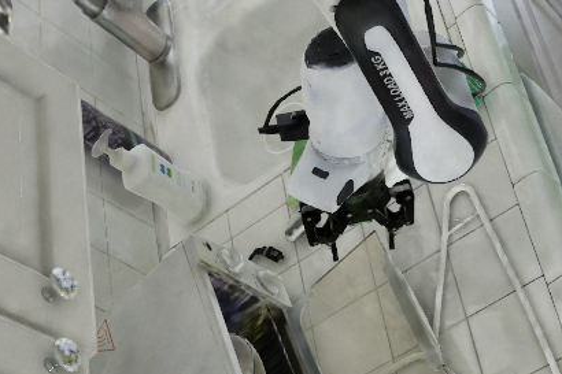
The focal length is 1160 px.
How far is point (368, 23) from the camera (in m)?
1.085
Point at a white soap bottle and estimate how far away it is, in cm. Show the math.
Position in the image: (143, 171)
Edges: (154, 202), (175, 167)
Span in pixels = √((175 − 154)² + (202 − 167)²) = 41 px
True span ≈ 6.5 cm
Distance = focal length × true span ÷ span in pixels = 1160 × 6.5 ÷ 41 = 183.9 cm
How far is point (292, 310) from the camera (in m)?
1.562
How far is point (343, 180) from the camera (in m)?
1.298
